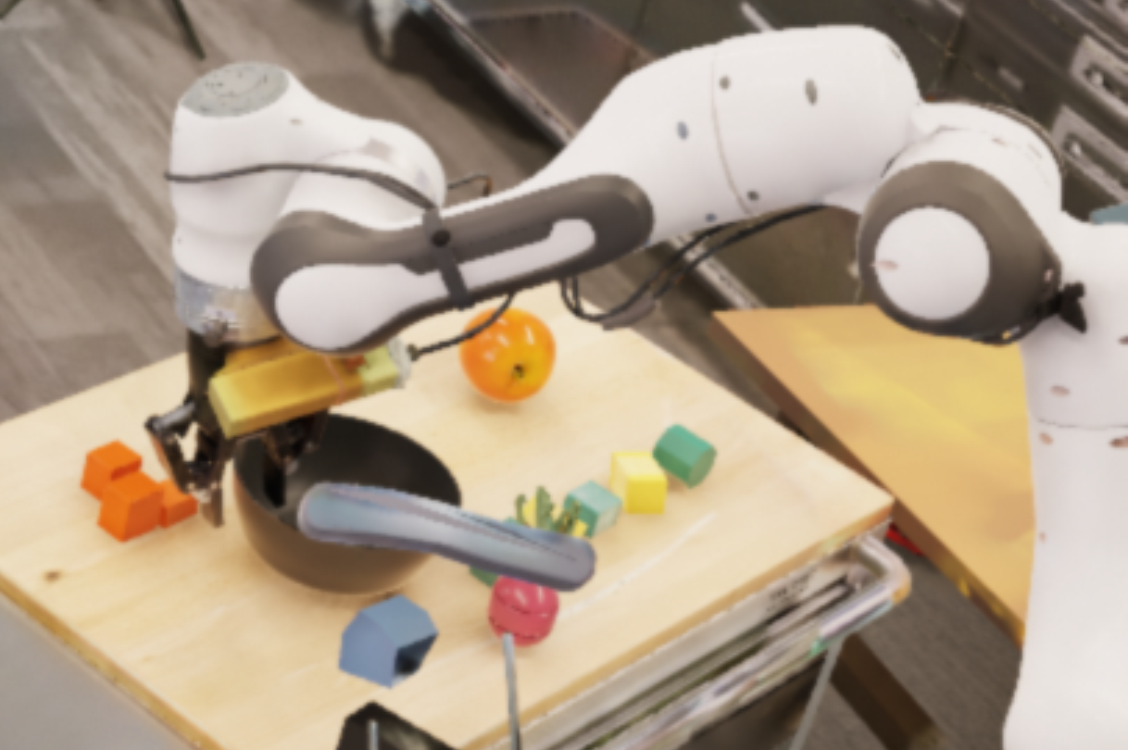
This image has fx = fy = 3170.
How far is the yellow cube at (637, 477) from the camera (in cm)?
253.6
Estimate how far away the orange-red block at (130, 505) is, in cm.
228.9
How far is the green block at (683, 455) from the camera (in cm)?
253.6
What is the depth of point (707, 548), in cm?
245.9
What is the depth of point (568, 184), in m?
1.932
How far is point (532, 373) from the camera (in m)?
2.531
